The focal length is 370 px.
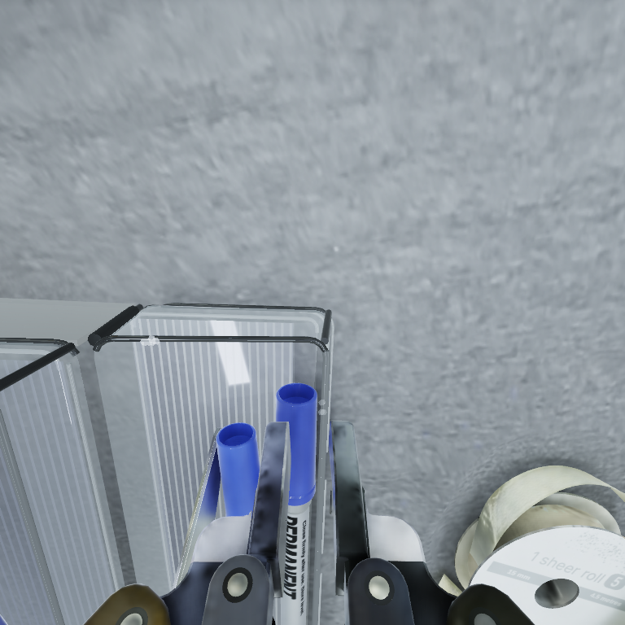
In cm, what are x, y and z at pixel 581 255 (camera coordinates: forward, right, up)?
(13.8, 10.0, 2.1)

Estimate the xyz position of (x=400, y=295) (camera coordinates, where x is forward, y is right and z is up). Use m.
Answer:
(0.144, 0.034, 0.007)

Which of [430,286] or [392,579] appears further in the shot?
[430,286]

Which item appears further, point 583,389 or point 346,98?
point 583,389

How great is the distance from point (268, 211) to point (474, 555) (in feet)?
0.619

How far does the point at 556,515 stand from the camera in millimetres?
170

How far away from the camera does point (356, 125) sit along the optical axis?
0.409 feet

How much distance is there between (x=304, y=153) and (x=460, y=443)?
0.455 ft

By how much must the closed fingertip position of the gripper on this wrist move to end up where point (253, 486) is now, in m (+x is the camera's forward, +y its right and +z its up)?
(0.032, -0.023, -0.028)

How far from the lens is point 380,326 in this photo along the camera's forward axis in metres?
0.150

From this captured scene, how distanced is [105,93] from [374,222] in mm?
99

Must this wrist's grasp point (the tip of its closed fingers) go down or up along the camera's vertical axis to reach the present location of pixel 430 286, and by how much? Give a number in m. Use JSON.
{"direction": "up", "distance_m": 0.051}

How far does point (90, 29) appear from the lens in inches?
4.63

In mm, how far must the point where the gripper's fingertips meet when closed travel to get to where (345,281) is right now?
61

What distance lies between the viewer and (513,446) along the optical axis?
167 millimetres

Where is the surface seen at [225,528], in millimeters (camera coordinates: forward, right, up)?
(86, -20, -50)

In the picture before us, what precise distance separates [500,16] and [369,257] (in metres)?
0.083

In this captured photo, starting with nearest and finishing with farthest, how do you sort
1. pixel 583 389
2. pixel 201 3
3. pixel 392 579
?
pixel 392 579, pixel 201 3, pixel 583 389

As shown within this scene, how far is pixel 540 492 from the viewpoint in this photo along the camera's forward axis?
0.516ft

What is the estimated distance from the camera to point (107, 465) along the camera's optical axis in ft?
0.571

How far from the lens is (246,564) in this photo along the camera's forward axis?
2.95 inches

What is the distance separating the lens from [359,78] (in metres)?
0.120

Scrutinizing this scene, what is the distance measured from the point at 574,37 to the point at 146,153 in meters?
0.143

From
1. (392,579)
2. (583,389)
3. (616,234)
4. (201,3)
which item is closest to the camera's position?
(392,579)

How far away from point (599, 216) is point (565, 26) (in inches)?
2.47

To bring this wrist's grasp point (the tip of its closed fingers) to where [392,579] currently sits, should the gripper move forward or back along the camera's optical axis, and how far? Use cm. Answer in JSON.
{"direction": "back", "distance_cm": 4.4}

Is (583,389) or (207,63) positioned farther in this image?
(583,389)
